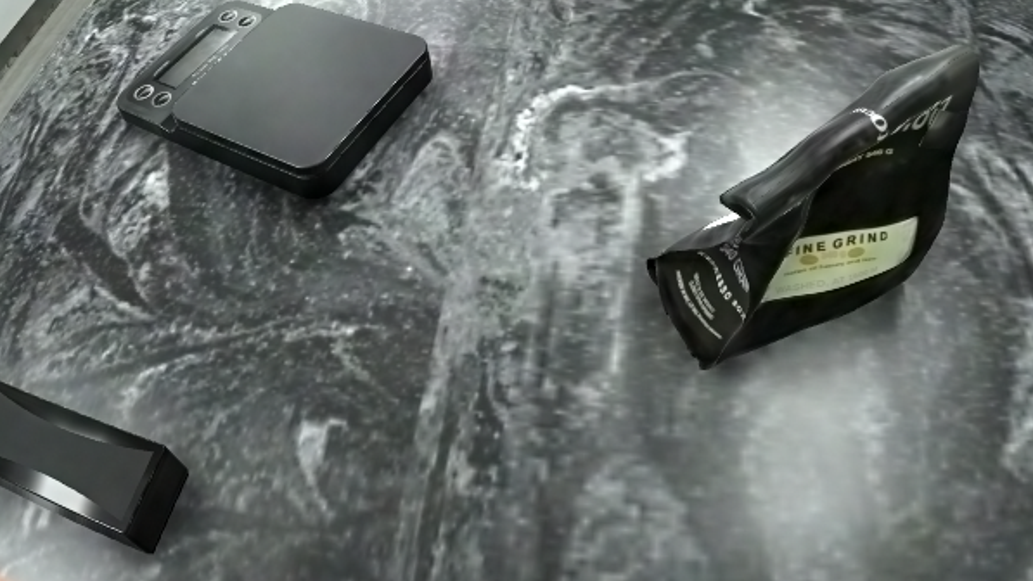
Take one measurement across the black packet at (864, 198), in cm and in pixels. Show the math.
Actual span ≈ 16.6 cm
Edge pixels: (680, 336), (965, 124)
Span in pixels = √((965 - 680)² + (336 - 124)²) = 355 px
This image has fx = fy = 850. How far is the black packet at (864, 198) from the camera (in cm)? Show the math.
Depth = focal length × actual span / span in pixels = 850 × 16.6 / 355 = 39.7 cm
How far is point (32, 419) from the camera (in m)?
0.338
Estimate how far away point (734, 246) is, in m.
0.367
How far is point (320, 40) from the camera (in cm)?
52.3
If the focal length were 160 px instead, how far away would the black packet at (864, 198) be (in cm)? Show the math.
Depth = focal length × actual span / span in pixels = 160 × 16.6 / 355 = 7.5 cm
